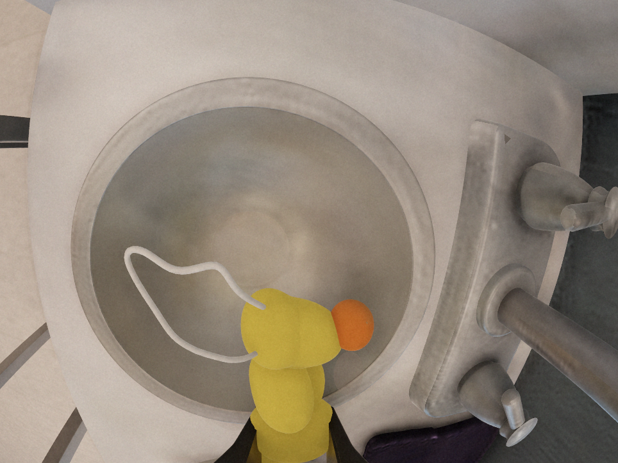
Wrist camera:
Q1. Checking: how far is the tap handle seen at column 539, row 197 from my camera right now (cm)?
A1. 9.0 centimetres

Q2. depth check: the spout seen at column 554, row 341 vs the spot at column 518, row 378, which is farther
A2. the spot at column 518, row 378

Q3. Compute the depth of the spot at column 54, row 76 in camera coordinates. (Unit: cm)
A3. 8.2 centimetres

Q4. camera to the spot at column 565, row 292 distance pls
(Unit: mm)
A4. 135 millimetres

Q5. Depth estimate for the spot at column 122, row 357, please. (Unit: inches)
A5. 4.5 inches

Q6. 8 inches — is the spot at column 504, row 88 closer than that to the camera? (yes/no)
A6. yes

